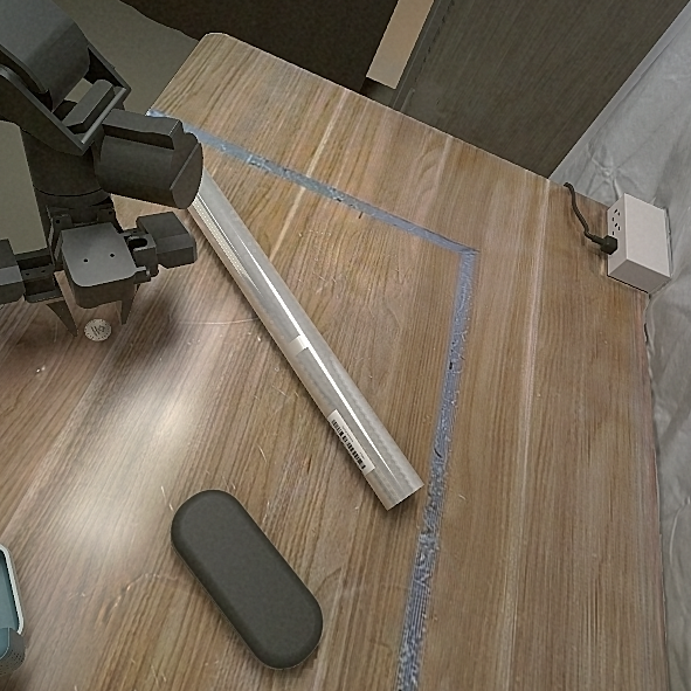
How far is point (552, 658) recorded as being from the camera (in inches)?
22.06

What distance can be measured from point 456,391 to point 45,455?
42.7 cm

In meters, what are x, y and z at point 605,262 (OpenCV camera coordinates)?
(0.381, -0.122, 0.863)

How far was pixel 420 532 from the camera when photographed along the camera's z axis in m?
0.580

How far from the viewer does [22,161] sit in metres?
1.669

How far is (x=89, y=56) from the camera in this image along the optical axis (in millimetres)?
413

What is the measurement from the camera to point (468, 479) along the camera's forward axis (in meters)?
0.624

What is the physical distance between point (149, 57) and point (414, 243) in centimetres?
172.5

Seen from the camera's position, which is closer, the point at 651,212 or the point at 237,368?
the point at 237,368

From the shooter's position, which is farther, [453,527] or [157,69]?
[157,69]

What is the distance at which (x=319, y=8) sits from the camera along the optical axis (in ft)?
6.232

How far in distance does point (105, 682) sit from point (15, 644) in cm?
10.0

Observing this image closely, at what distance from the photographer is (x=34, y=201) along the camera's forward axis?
5.312 feet

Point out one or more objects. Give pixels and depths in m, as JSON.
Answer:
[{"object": "black glasses case", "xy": [281, 605], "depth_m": 0.479}, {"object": "white power socket box", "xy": [627, 219], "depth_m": 0.857}]

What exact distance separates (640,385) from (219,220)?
0.568 m

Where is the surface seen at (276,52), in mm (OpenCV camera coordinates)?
(-247, -1051, 2073)

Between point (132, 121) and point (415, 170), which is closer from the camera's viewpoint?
point (132, 121)

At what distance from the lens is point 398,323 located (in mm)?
695
